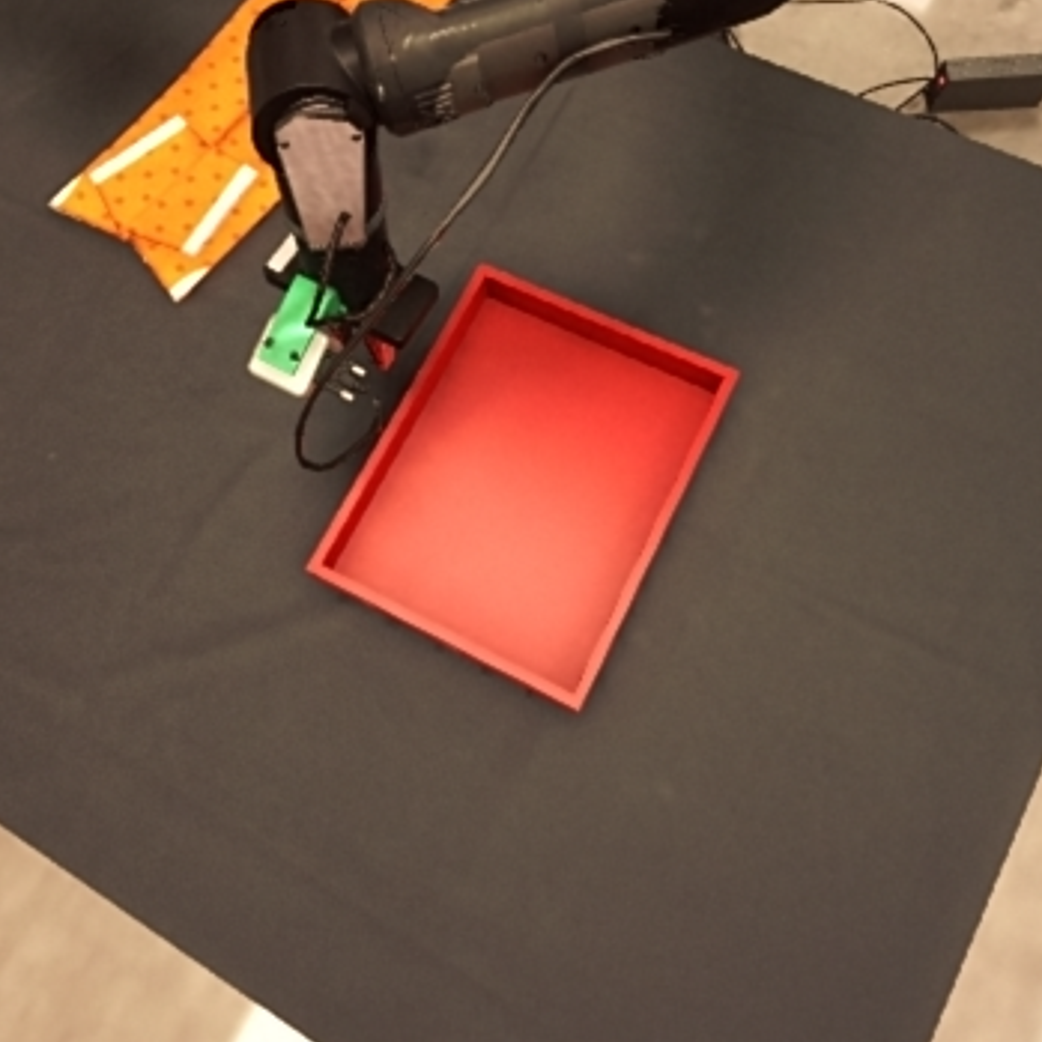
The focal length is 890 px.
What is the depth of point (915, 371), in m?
0.721
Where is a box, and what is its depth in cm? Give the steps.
Pixel: (586, 485)
Endpoints: (442, 641), (604, 317)
Apparent span = sqrt((604 - 442)^2 + (641 - 317)^2) = 362 px
Actual span ≈ 28.9 cm
Depth = focal length * actual span / apparent span = 890 * 28.9 / 362 = 71.1 cm
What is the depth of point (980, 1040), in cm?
133.9
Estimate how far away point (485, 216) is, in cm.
79.3
